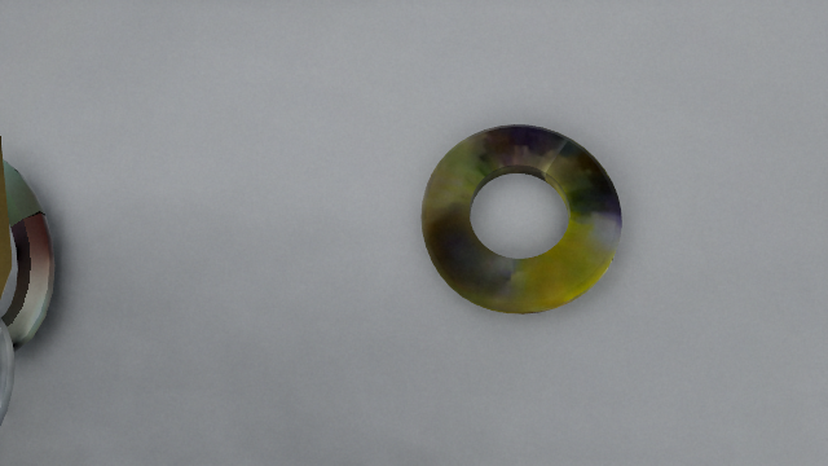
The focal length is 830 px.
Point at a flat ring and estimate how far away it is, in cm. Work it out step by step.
Position in the image: (594, 223)
Edge pixels: (424, 243), (617, 194)
Size in the image = sqrt((617 - 424)^2 + (243 - 194)^2) = 199 px
Physical size ≈ 3.6 cm
Distance = focal length * physical size / size in the image = 830 * 3.6 / 199 = 15.0 cm
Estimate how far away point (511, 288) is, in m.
0.147
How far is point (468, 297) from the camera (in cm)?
14.9
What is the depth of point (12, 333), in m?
0.155
